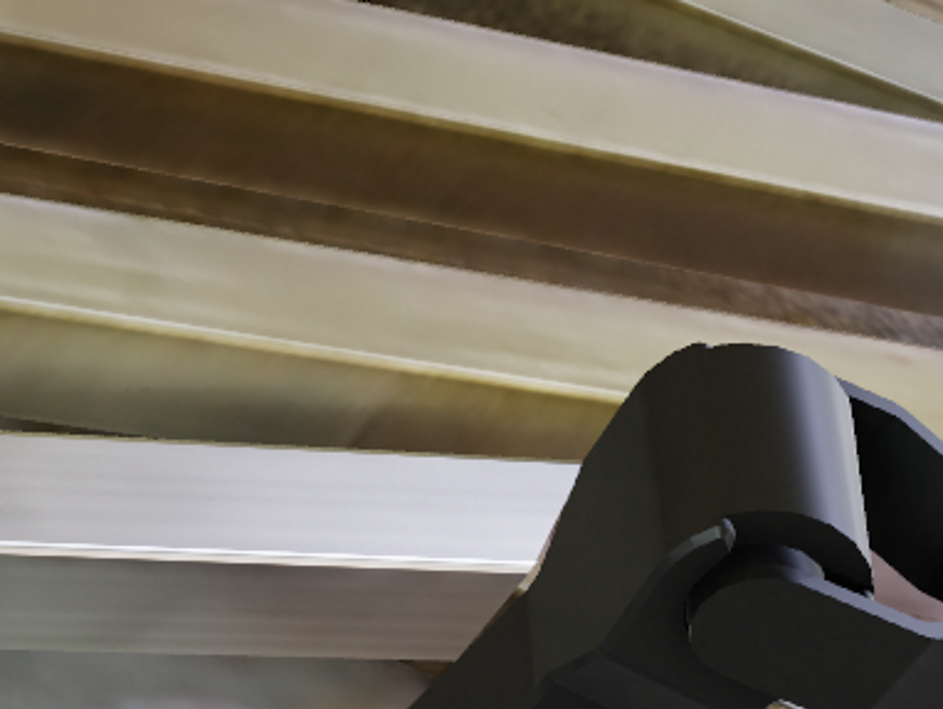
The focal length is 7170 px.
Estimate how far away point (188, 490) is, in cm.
211.6
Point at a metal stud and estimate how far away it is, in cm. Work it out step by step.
Position in the image: (169, 542)
Opposite edges: (280, 656), (291, 447)
Apparent size = √((291 - 280)² + (656 - 447)²) = 209 px
Actual size ≈ 6.3 cm
Distance = focal length × actual size / apparent size = 7170 × 6.3 / 209 = 216.1 cm
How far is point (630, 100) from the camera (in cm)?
240.9
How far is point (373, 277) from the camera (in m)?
2.23
